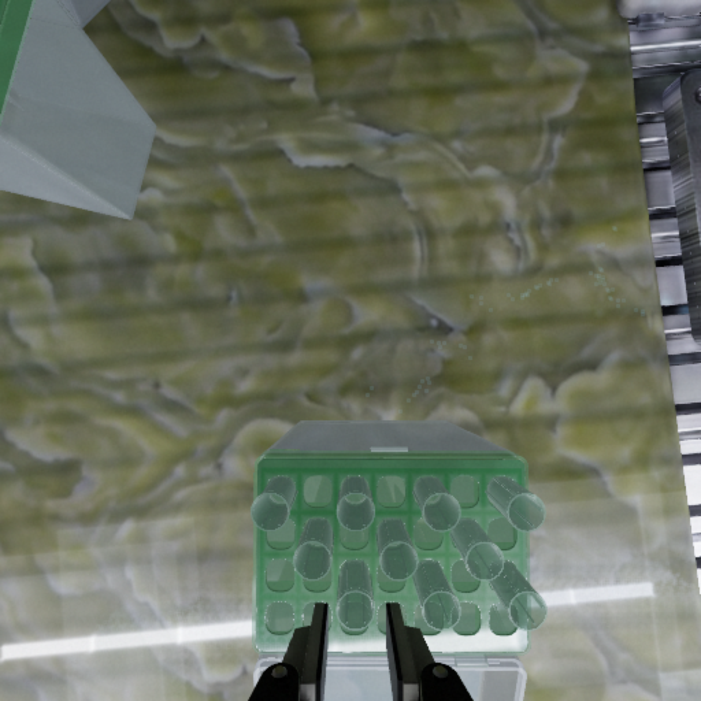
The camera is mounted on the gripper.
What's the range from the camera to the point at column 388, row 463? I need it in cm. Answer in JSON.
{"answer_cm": 16.9}
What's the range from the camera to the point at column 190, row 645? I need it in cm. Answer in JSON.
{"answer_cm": 29.3}
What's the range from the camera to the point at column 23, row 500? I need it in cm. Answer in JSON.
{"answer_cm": 29.8}
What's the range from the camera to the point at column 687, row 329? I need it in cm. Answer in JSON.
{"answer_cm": 30.4}
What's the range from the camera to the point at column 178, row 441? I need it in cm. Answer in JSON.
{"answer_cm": 30.0}
